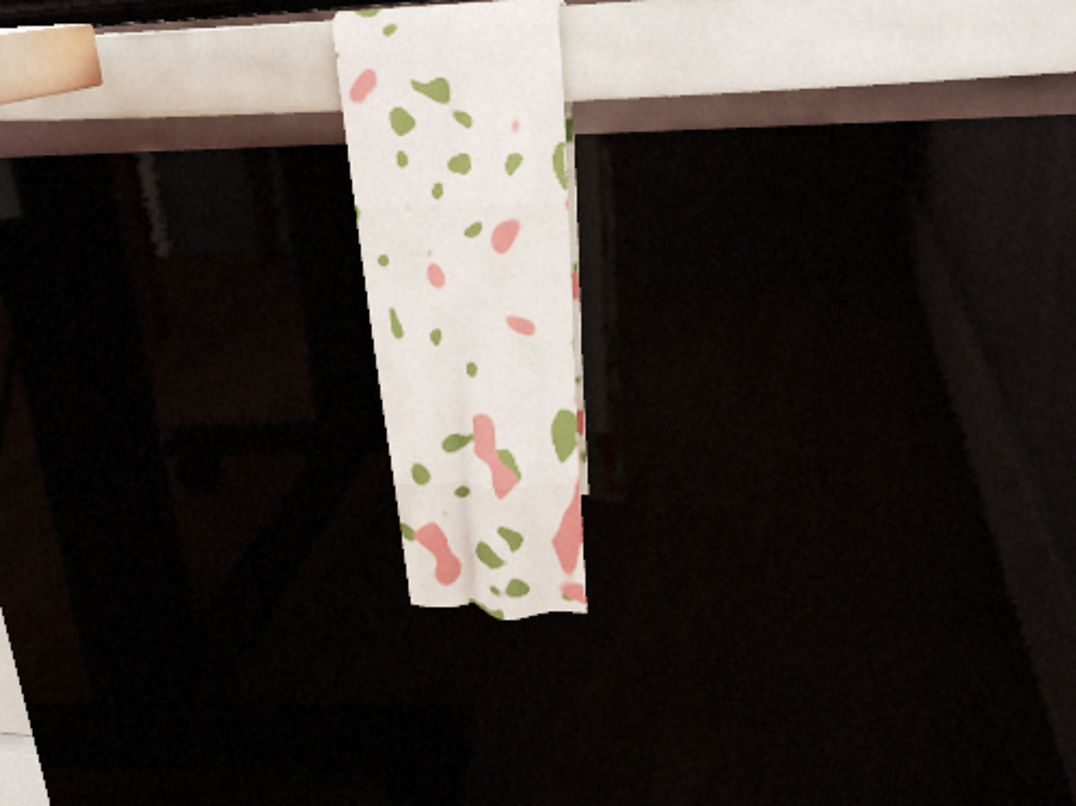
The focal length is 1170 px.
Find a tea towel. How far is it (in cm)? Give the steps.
Position in the image: (415, 81)
Edge pixels: (448, 4), (488, 613)
Apparent span = √((488 − 448)² + (613 − 4)²) = 610 px
Real span ≈ 32.4 cm
Distance from the camera = focal length × real span ÷ apparent span = 1170 × 32.4 ÷ 610 = 62.1 cm
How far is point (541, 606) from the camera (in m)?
0.643
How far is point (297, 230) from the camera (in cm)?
68.3
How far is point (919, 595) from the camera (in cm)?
66.7
